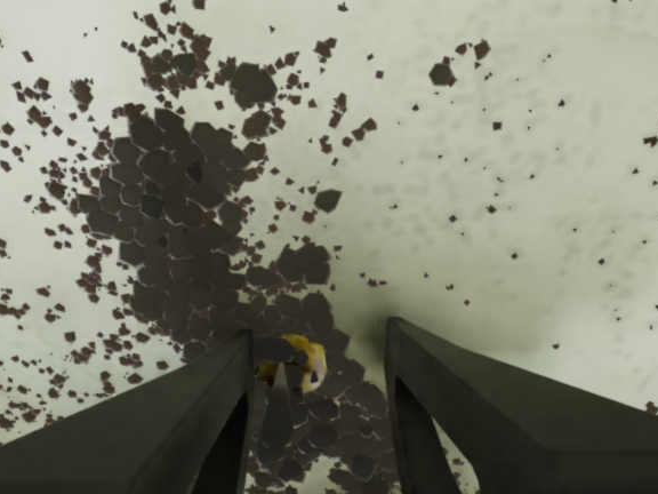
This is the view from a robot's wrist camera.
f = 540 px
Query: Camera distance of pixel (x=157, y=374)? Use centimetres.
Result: Approximately 12.7 centimetres
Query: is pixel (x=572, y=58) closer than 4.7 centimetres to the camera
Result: No
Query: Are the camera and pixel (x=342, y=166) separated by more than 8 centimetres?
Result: Yes
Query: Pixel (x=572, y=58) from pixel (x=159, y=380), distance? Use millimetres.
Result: Approximately 92 millimetres
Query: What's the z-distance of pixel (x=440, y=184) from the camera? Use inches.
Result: Approximately 4.4 inches
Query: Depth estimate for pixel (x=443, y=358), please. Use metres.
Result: Approximately 0.083 metres
